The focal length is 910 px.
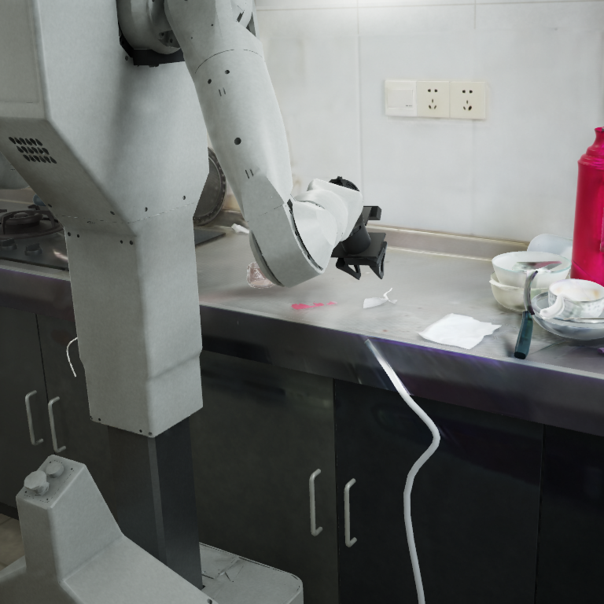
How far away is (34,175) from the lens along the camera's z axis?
1538 millimetres

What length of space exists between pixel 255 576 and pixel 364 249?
0.752 meters

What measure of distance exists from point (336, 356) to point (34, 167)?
2.191 ft

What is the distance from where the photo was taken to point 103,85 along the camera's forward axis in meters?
1.451

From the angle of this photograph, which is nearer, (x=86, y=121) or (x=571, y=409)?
(x=86, y=121)

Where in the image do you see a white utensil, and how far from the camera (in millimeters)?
(557, 306), 1668 millimeters

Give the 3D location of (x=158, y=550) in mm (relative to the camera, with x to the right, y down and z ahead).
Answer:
(-285, 492, 1807)

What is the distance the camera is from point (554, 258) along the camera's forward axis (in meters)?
1.903

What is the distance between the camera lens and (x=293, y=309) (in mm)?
1905

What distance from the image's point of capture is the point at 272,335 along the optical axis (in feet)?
6.112

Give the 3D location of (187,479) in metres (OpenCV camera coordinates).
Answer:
(-0.231, 0.358, 1.841)

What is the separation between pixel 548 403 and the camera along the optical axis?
61.85 inches

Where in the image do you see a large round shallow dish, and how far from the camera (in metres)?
(573, 333), 1.640 metres

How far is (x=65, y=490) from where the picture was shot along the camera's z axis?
1.573 meters

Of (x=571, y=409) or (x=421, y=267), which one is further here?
(x=421, y=267)

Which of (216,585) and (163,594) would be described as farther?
(216,585)

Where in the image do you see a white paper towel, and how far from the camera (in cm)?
(458, 325), 175.9 cm

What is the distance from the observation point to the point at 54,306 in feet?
7.247

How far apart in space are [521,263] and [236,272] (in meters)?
0.680

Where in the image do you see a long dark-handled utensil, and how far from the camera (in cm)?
[524, 341], 161.1 cm

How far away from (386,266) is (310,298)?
29.3 cm
